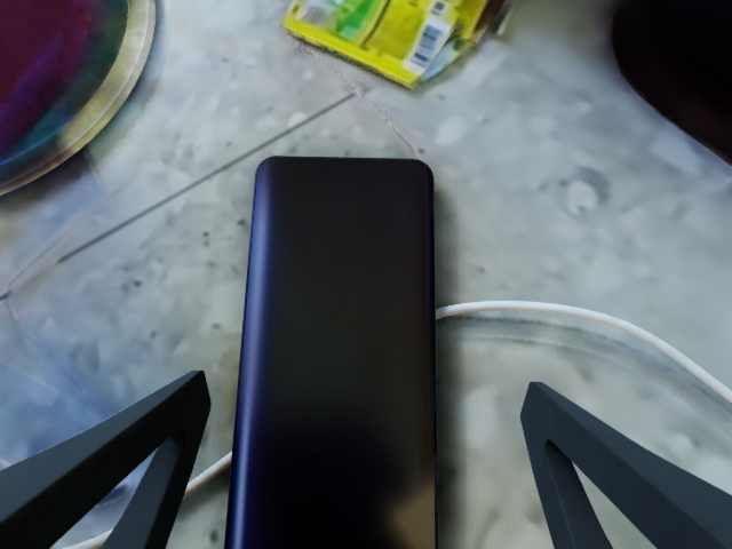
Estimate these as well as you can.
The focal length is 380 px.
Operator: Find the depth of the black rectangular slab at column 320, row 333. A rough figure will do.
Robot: Somewhere near 5 inches.
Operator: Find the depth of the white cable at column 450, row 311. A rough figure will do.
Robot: Somewhere near 5 inches.
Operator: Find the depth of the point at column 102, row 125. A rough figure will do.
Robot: Somewhere near 6 inches.
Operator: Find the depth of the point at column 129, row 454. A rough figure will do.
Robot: Somewhere near 3 inches.
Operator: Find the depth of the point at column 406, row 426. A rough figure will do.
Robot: Somewhere near 5 inches.
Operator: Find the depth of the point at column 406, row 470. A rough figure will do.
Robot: Somewhere near 5 inches.
